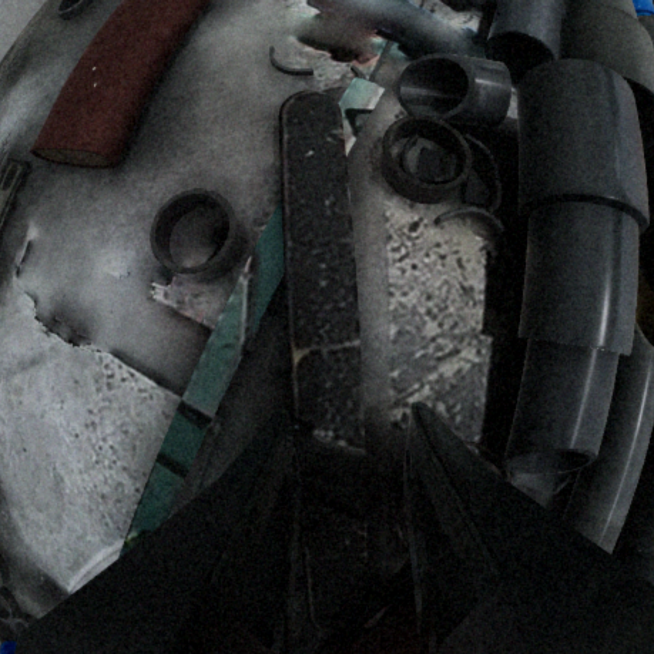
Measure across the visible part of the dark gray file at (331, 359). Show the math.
Actual span ≈ 2.0 cm
Opposite edges: (289, 362), (361, 358)
Span in pixels = √((361 − 289)² + (362 − 358)²) = 72 px
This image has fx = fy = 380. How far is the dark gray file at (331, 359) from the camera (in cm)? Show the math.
Depth = focal length × actual span ÷ span in pixels = 380 × 2.0 ÷ 72 = 10.6 cm
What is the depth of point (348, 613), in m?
0.10
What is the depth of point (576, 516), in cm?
9.0
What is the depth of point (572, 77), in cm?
6.8
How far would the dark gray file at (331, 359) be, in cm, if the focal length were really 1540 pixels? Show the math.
Depth = focal length × actual span ÷ span in pixels = 1540 × 2.0 ÷ 72 = 42.8 cm
